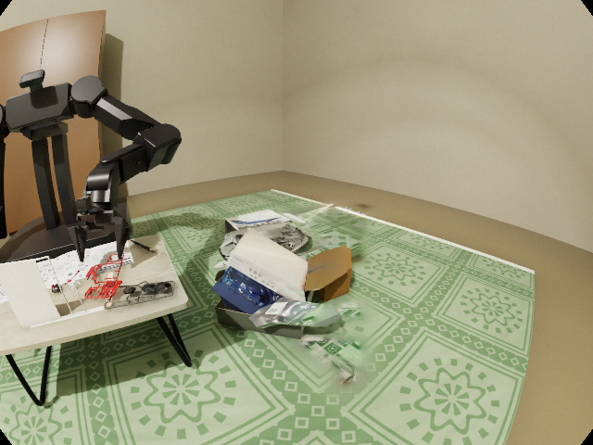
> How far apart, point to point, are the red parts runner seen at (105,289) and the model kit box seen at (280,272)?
About 42.9 cm.
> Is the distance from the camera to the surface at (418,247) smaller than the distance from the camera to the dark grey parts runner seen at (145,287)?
No
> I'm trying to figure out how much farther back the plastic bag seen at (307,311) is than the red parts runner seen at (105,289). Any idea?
Something like 20.6 cm.
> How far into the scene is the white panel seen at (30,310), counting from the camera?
It's about 23.3 cm away.
